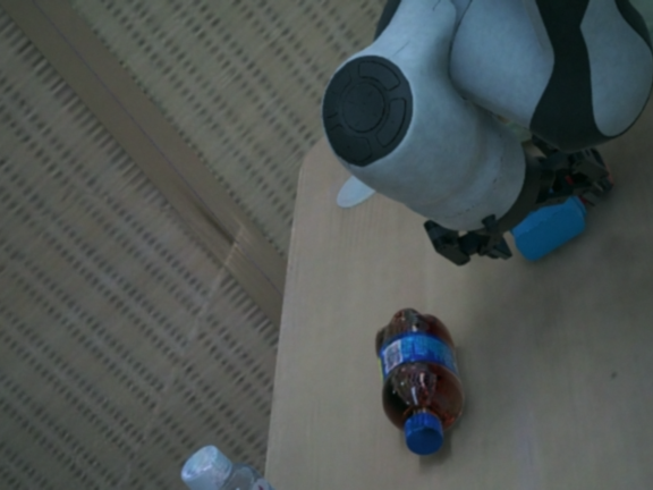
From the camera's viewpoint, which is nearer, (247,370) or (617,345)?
(617,345)

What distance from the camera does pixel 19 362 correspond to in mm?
2117

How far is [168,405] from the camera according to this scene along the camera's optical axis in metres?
2.184

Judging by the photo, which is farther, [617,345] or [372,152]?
[617,345]

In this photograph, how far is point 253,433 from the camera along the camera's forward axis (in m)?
2.224

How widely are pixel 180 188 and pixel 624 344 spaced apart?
952 millimetres

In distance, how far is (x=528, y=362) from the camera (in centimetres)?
133.4

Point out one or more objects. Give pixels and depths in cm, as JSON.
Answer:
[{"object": "brown drink bottle", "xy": [424, 378], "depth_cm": 131.5}]

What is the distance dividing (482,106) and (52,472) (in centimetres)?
121.0

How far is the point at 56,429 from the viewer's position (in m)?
2.153

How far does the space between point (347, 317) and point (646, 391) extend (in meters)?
0.438

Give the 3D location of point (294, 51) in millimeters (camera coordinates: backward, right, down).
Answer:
(-2134, -41, -247)

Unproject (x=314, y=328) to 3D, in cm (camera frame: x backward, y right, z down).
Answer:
(-161.6, -1.2, 8.1)

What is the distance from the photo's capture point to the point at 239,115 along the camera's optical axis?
2.126 meters

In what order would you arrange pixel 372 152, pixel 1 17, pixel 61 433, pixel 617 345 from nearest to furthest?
pixel 372 152, pixel 617 345, pixel 1 17, pixel 61 433

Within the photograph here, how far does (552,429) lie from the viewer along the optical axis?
124.8 cm

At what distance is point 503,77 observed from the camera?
1076mm

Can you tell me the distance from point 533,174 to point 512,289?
21.4cm
